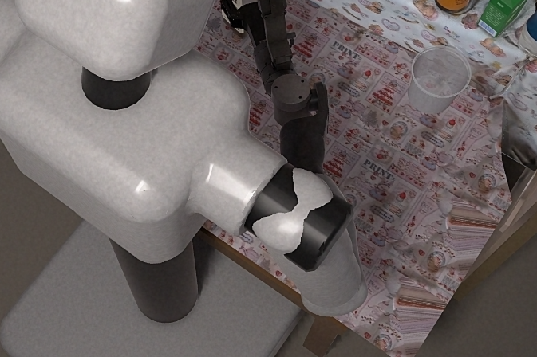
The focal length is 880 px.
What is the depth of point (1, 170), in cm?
218.3
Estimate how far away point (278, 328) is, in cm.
173.7
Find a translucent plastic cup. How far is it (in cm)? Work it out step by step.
Pixel: (448, 72)
Endpoints: (411, 103), (459, 51)
Size in pixels = sqrt((459 - 411)**2 + (103 - 51)**2) = 71 px
Real size ~ 12.7 cm
Distance = focal length * real size / size in pixels = 880 * 12.7 / 71 = 157.4 cm
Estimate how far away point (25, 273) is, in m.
2.073
